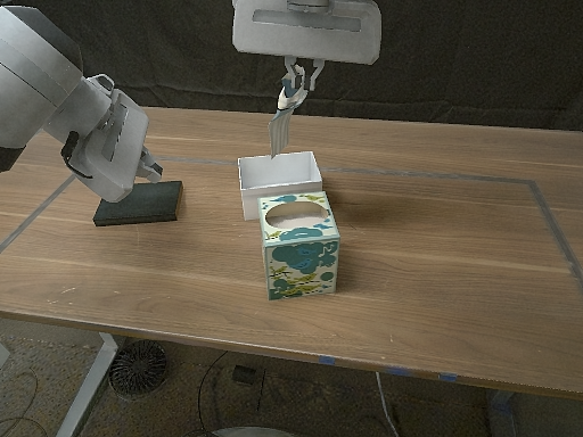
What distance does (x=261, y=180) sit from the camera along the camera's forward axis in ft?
2.821

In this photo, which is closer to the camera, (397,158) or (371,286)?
(371,286)

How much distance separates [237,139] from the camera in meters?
1.029

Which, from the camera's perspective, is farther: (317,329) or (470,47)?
(470,47)

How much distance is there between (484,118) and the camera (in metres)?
1.055

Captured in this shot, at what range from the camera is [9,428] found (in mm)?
1328

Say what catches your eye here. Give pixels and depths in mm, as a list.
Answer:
- teal bird tissue box [294, 255]: 573 mm

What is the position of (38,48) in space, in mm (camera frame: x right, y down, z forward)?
(-246, -165, 379)

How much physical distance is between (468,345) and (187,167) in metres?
0.695

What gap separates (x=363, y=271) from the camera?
2.230 feet

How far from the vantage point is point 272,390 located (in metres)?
1.406

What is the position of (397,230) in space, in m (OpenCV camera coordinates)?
(0.206, 0.023, 0.756)

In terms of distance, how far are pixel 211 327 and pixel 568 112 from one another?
1.037 metres

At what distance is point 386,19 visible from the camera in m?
0.927

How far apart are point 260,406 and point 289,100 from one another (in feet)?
3.806

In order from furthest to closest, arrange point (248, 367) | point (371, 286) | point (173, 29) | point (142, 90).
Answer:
point (248, 367)
point (142, 90)
point (173, 29)
point (371, 286)

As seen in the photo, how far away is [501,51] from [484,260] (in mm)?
555

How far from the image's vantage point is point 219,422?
1328mm
